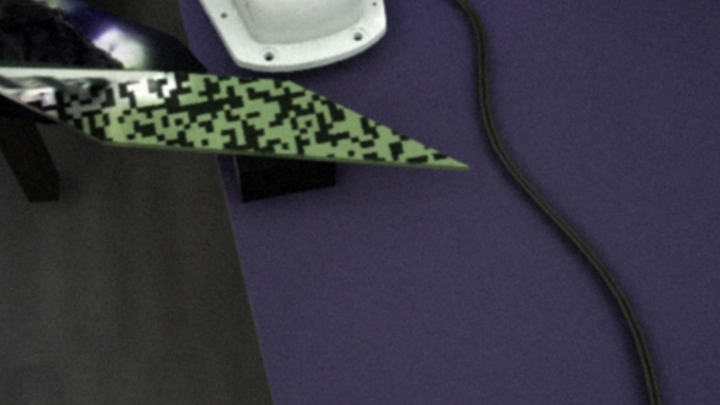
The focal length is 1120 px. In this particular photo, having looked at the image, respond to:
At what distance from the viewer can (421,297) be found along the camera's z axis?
916mm

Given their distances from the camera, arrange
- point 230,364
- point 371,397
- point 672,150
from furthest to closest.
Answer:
point 230,364, point 672,150, point 371,397

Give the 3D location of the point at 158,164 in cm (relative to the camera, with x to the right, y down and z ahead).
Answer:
(-35.1, -6.6, 196.2)

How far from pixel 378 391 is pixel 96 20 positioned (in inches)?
16.49

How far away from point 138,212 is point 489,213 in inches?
42.85

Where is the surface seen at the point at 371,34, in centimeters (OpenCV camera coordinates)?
(1.0, -14.7, 98.0)

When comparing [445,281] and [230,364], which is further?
[230,364]

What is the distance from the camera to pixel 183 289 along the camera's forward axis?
6.133ft

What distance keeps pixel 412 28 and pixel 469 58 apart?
60 mm

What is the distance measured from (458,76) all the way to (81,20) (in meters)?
0.341

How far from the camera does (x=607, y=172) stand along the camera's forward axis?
0.973m

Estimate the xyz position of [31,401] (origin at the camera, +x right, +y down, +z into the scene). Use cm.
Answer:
(-51.9, 31.4, 178.4)

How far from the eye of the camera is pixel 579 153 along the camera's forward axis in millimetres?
979

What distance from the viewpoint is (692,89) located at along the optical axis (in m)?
1.013

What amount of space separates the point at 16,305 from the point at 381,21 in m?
1.090

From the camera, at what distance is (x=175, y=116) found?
0.902 meters

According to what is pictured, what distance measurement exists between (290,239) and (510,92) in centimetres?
24.2

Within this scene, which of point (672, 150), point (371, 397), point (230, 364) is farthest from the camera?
point (230, 364)

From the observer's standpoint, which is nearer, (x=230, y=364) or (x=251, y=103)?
(x=251, y=103)

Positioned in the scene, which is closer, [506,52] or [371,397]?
[371,397]

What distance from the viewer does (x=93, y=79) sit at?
912mm

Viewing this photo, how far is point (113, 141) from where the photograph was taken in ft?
2.922

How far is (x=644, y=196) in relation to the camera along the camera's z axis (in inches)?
37.98
